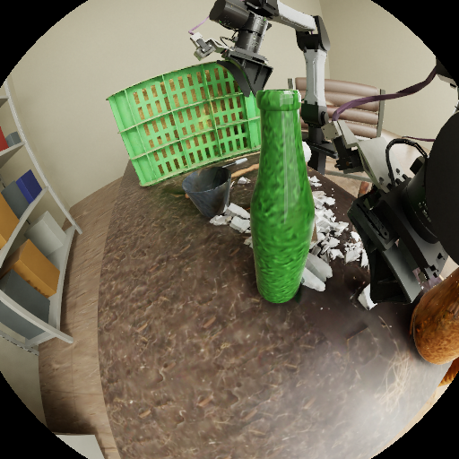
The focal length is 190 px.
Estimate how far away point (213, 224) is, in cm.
35.1
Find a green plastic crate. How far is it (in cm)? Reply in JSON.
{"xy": [149, 173], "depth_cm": 50.0}
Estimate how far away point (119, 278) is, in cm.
29.2
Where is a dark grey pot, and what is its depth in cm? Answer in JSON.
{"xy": [204, 185], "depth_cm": 38.5}
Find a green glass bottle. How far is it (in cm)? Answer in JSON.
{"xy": [281, 275], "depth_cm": 16.8}
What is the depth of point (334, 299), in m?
0.206
